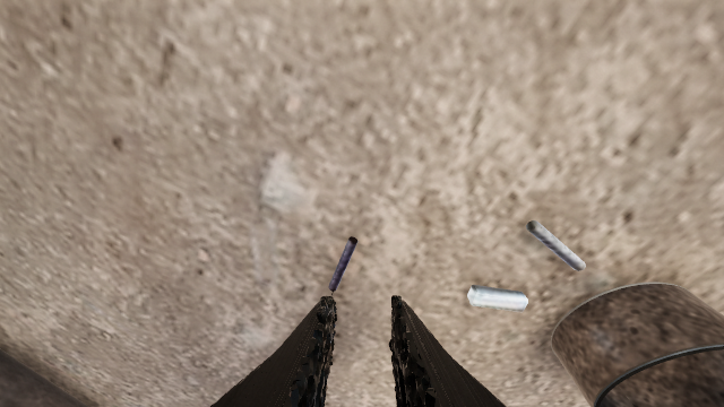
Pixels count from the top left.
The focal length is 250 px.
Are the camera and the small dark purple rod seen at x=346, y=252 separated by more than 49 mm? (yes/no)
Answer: yes
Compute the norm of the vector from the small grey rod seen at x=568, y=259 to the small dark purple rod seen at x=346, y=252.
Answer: 85 mm
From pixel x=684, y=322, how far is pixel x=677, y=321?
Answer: 2 mm
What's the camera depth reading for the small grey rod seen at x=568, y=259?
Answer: 96 mm
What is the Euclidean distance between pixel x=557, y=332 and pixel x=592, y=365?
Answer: 18 mm
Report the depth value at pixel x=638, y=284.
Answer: 102 mm
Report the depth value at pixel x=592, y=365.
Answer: 98 mm
